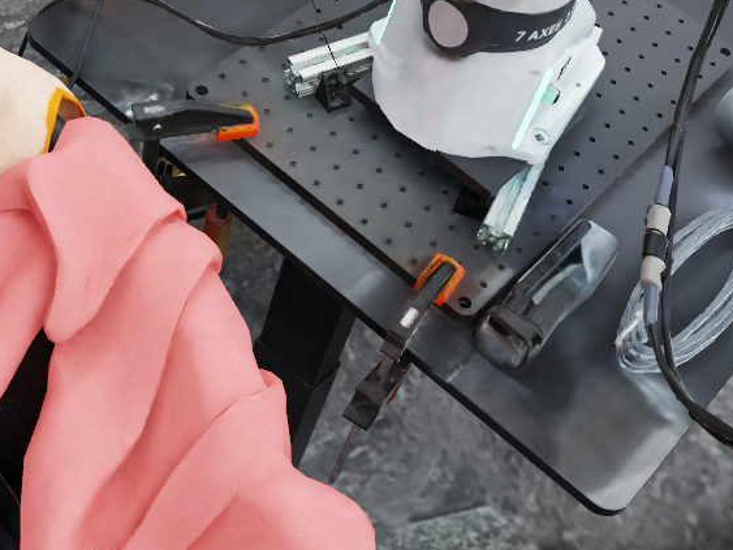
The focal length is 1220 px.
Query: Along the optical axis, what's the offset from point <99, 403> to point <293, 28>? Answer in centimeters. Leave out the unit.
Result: 41.7
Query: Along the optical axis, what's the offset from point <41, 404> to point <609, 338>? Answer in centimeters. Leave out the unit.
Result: 25.7
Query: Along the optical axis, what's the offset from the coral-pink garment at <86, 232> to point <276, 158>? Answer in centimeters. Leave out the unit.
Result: 33.1
